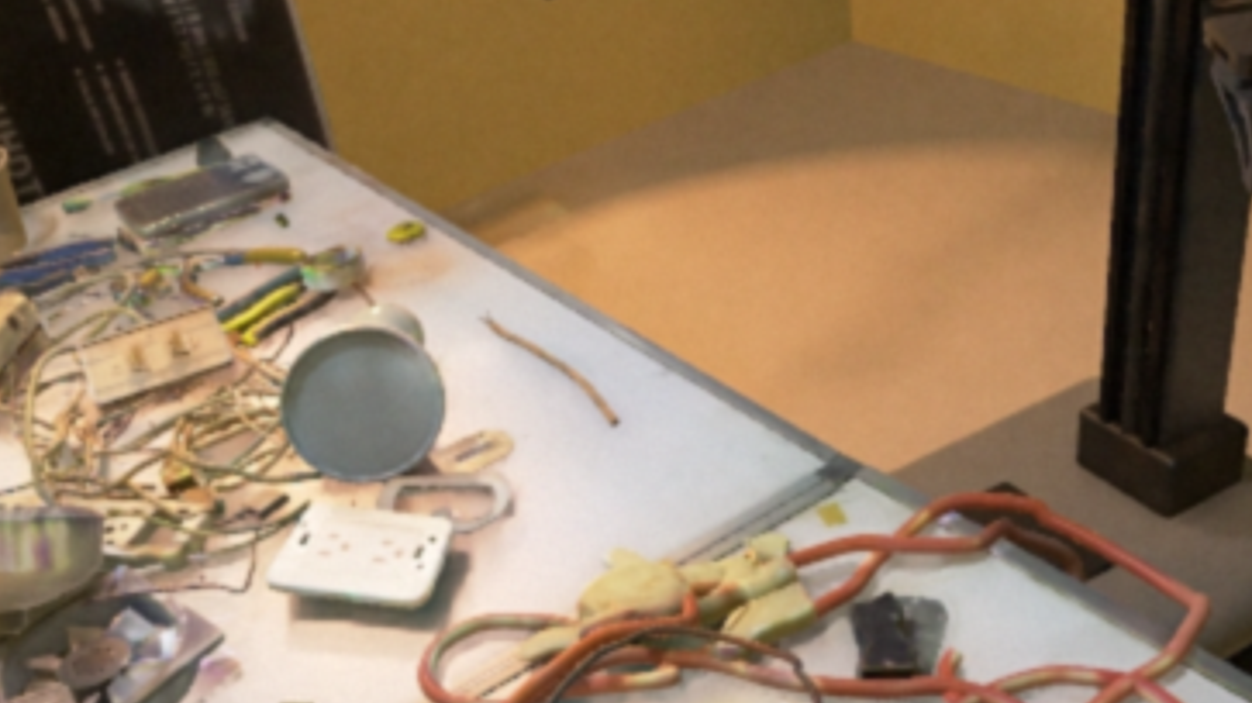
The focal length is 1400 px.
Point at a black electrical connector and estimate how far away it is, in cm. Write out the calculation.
Position in the image: (905, 632)
Endpoints: (852, 635), (944, 635)
Apparent size = 944 - 852 = 92 px
True size ≈ 5.1 cm
Depth = focal length · true size / apparent size = 1400 · 5.1 / 92 = 77.6 cm
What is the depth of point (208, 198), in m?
1.366
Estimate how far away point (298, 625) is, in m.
0.865
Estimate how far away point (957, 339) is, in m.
2.424
